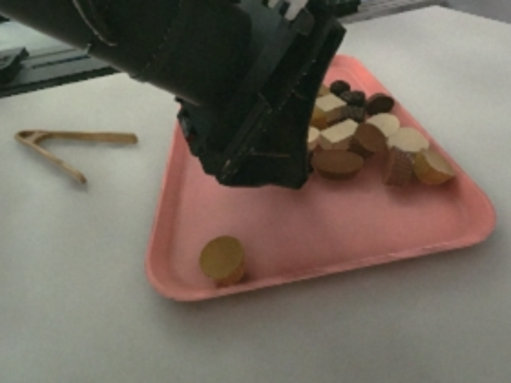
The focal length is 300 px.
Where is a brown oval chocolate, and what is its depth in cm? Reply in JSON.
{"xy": [334, 163], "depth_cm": 23.6}
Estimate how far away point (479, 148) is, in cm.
26.1
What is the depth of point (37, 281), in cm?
19.1
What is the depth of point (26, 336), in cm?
16.5
